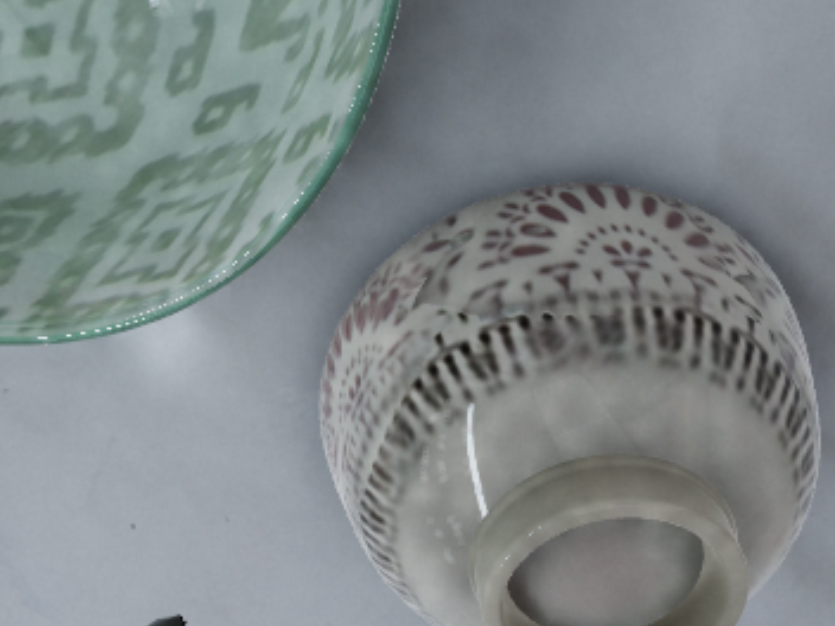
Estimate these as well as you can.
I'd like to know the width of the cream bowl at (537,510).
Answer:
about 98mm
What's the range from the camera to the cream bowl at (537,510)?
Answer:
about 121mm
